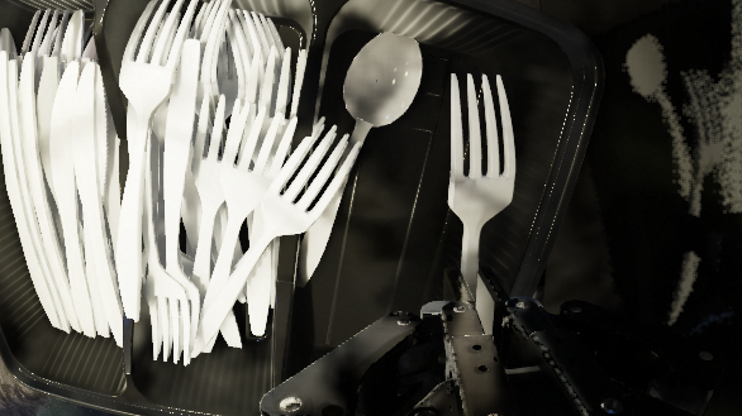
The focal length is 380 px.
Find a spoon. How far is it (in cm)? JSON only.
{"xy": [358, 87], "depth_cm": 18.4}
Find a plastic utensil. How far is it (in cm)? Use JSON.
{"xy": [179, 101], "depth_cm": 13.9}
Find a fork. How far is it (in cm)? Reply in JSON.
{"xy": [498, 190], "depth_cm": 13.3}
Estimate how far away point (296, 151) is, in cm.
15.7
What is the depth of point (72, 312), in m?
0.187
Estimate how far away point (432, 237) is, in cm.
23.1
